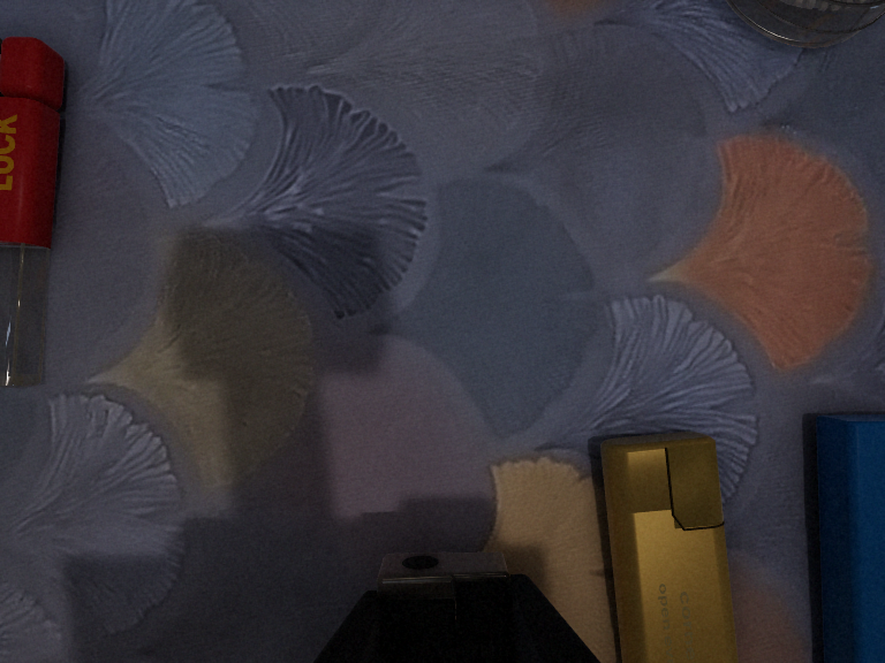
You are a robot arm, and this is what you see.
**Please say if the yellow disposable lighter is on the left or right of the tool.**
right

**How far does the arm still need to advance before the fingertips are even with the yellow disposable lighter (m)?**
0.014

